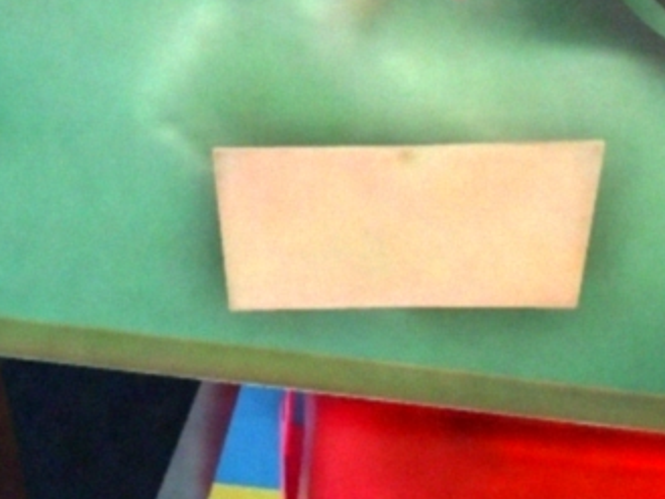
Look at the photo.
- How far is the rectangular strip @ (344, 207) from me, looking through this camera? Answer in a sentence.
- The range from the camera to the rectangular strip @ (344, 207) is 11 cm.
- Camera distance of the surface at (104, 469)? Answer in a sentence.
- The range from the camera to the surface at (104, 469) is 40 cm.
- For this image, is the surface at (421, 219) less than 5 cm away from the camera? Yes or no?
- no
